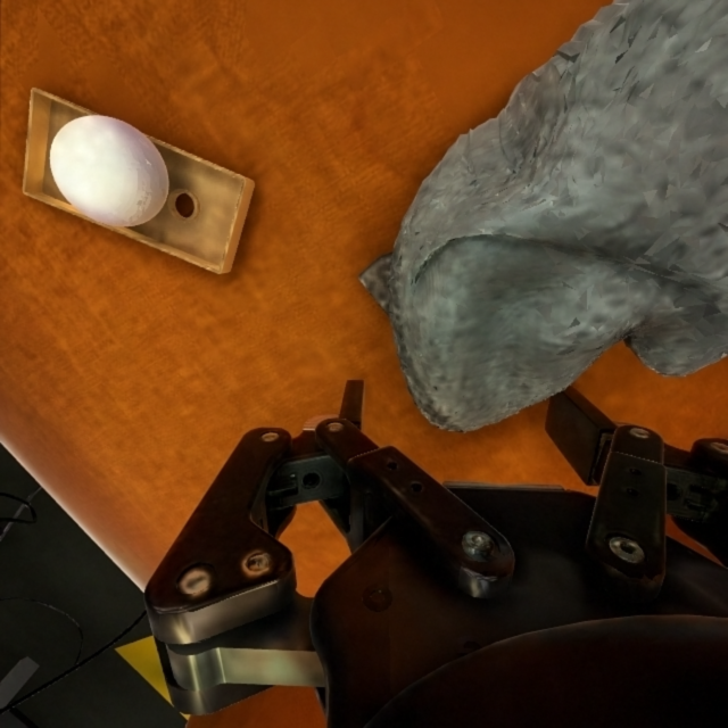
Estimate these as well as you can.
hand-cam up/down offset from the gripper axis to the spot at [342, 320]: Up: 2.9 cm.
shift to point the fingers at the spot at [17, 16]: Left: 17.0 cm, up: 14.3 cm.
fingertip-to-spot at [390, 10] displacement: Left: 2.8 cm, up: 14.0 cm, forward: 1.7 cm.
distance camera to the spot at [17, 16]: 15.0 cm.
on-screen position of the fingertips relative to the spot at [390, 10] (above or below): Below.
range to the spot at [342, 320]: 17.5 cm.
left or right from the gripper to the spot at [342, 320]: Left.
